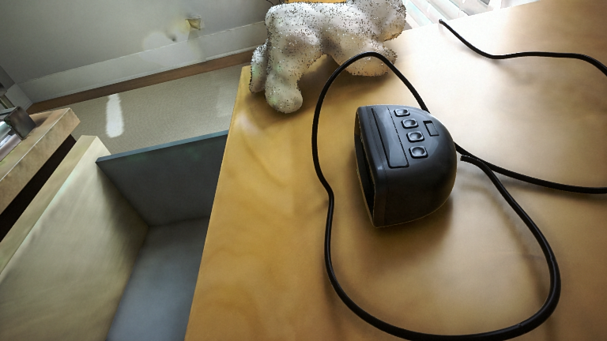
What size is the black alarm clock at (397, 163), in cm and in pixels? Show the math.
Actual size ≈ 7.0 cm
Edges: (357, 168), (456, 157)
Size in the image = √((456 - 357)² + (168 - 157)²) = 100 px
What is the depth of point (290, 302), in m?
0.206
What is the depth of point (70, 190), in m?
0.465
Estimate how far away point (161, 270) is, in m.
0.543
